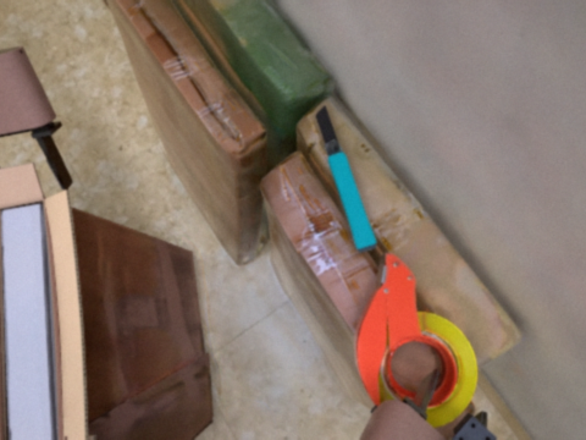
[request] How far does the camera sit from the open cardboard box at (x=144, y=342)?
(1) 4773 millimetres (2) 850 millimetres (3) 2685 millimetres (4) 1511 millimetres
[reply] 2
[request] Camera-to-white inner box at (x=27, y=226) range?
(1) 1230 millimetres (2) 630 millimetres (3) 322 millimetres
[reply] 2
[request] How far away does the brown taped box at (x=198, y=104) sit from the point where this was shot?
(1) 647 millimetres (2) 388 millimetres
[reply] 1
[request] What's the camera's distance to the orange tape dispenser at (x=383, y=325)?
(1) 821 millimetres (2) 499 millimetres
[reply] 2
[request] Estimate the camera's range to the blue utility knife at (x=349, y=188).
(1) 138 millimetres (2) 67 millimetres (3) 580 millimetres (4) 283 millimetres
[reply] 3
